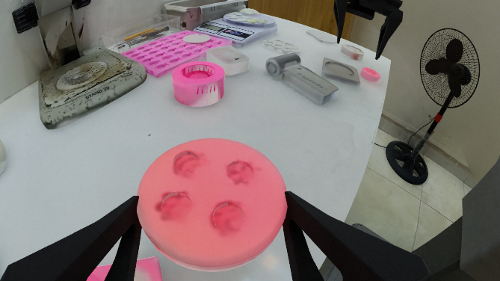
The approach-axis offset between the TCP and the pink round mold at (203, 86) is 0.198 metres.
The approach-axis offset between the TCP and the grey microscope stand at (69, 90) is 0.233 metres.
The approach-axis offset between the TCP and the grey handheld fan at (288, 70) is 0.275 metres.
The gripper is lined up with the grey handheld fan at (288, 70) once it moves 0.128 metres to the right and 0.023 metres up.
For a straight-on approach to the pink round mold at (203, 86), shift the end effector 0.010 metres to the left and 0.012 metres up.
